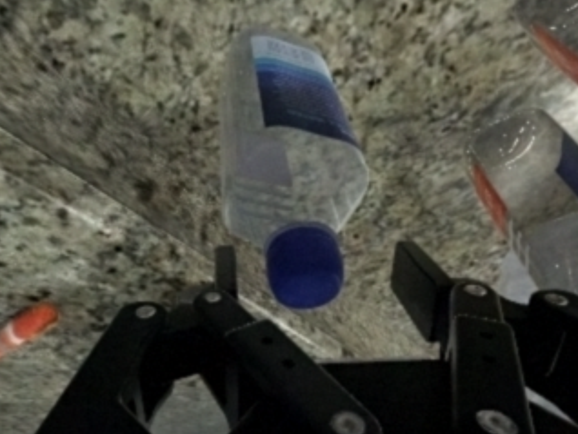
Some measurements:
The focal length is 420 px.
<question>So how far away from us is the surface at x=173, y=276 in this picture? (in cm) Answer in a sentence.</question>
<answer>The surface at x=173, y=276 is at a depth of 24.9 cm.</answer>
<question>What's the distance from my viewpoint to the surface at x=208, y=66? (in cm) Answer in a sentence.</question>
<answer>The range from the camera to the surface at x=208, y=66 is 28.2 cm.</answer>
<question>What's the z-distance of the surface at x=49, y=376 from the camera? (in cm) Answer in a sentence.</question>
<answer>The camera sees the surface at x=49, y=376 at a depth of 32.0 cm.</answer>
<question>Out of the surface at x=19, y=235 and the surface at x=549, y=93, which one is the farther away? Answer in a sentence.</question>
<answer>In this photo, of the surface at x=19, y=235 and the surface at x=549, y=93, the more distant one is the surface at x=549, y=93.</answer>
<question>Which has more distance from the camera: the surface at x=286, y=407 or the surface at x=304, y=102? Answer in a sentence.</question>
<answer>Comparing how far the surface at x=304, y=102 and the surface at x=286, y=407 are from the camera, the farther is the surface at x=304, y=102.</answer>
